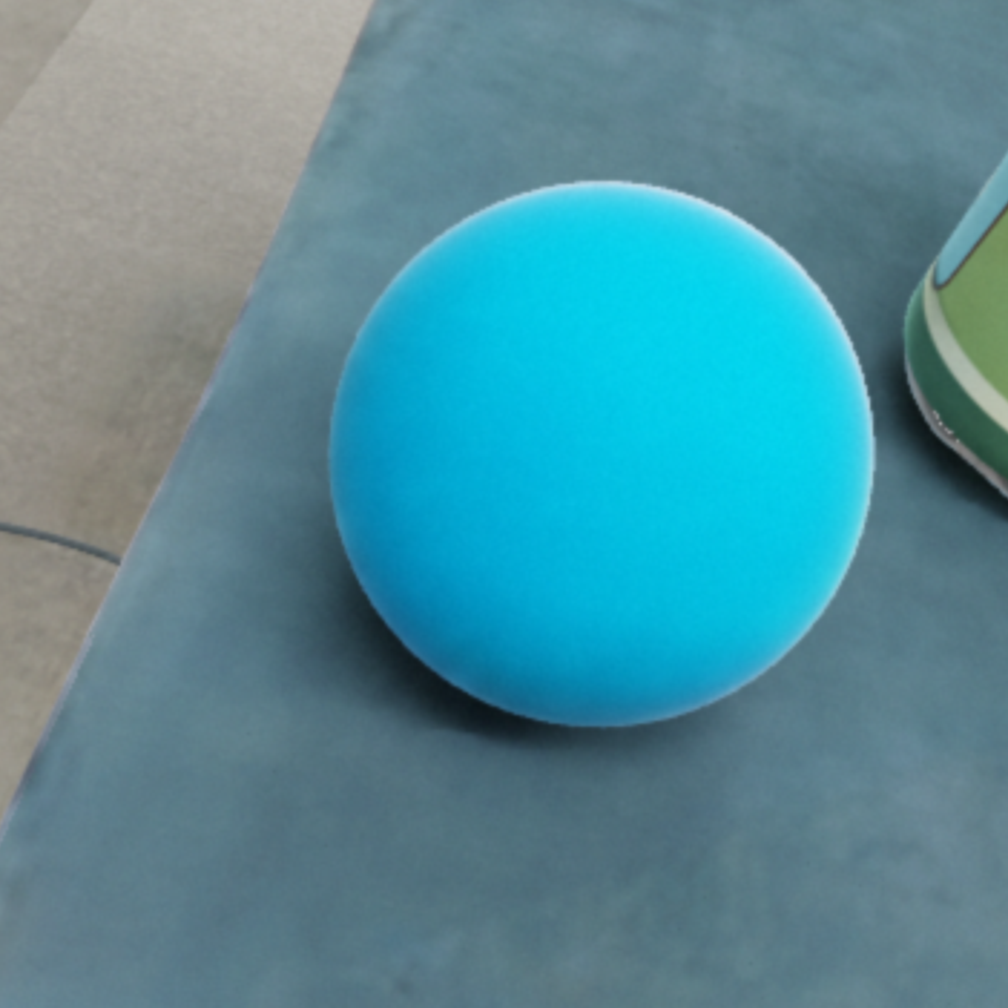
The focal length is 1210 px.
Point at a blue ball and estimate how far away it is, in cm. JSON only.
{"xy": [690, 475], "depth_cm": 11.5}
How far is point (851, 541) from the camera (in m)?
0.131
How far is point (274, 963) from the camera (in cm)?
13.3
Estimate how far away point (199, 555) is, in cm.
16.1
